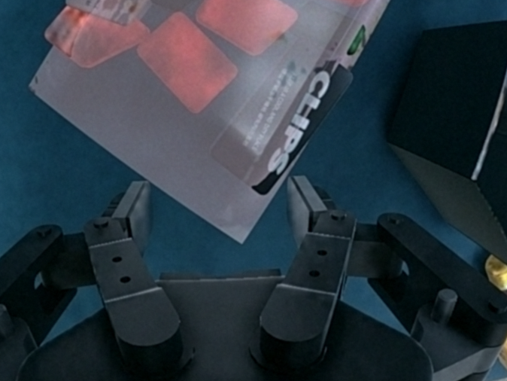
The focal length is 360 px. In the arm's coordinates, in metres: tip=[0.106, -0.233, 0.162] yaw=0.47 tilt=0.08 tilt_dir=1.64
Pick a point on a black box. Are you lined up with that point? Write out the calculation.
Black box: pixel (448, 137)
Where the gripper would land: (215, 156)
Offset right in the image ≈ 0.125 m
Offset up in the image ≈ 0.021 m
Image right, in the arm's axes = (cos(yaw), sin(yaw)) = (cos(0.47), sin(0.47)) = (0.892, 0.453)
Image up, in the arm's axes = (-sin(yaw), cos(yaw)) = (-0.453, 0.892)
Move = offset right × image right + offset up × image up = 0.125 × (0.892, 0.453) + 0.021 × (-0.453, 0.892) = (0.102, 0.075) m
Goal = tip + move = (0.106, -0.233) + (0.102, 0.075) = (0.208, -0.158) m
Distance to move = √(0.102² + 0.075²) = 0.127 m
Lined up (within 0.02 m)? 0.127 ≥ 0.02, so no
